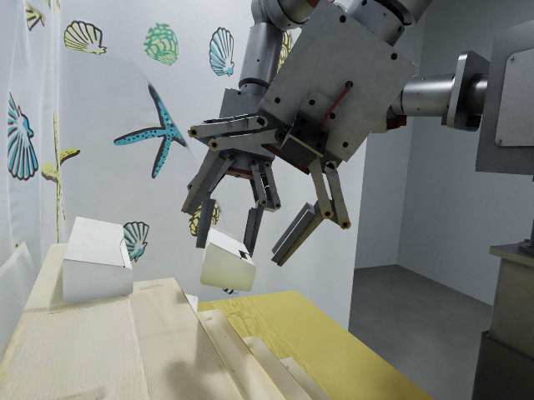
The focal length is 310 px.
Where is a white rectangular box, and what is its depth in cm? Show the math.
Pixel: (104, 272)
Edges: (63, 260), (129, 260)
Size in pixels = 129 - 63 = 66 px
Actual size ~ 5.1 cm
Depth = focal length * actual size / size in pixels = 310 * 5.1 / 66 = 24.0 cm
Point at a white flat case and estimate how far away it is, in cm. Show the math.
Pixel: (222, 268)
Edges: (203, 253), (252, 261)
Size in pixels = sqrt((252 - 203)**2 + (261 - 253)**2) = 50 px
Actual size ~ 4.8 cm
Depth = focal length * actual size / size in pixels = 310 * 4.8 / 50 = 29.8 cm
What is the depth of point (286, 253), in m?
0.29
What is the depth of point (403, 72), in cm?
21.7
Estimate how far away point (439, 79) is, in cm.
74.5
